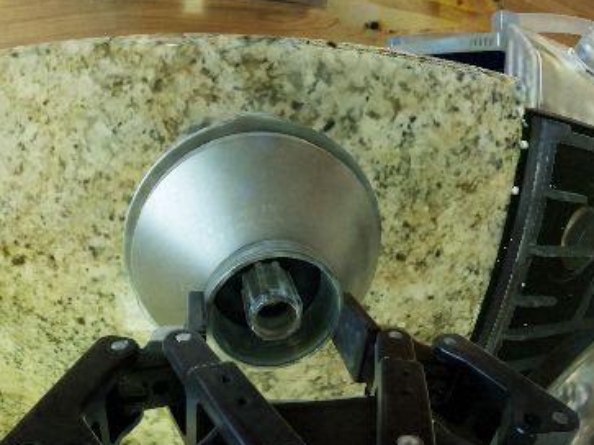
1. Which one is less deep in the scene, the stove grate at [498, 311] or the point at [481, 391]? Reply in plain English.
The point at [481, 391], I think.
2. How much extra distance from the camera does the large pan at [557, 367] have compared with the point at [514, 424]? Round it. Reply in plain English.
28 centimeters.
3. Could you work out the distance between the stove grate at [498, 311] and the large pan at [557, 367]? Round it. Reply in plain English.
Close to 10 centimeters.
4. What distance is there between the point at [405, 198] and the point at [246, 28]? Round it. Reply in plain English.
About 95 centimeters apart.
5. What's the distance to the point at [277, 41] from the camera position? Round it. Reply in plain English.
28 centimeters.
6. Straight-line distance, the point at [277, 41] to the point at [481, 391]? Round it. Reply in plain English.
That's roughly 26 centimeters.
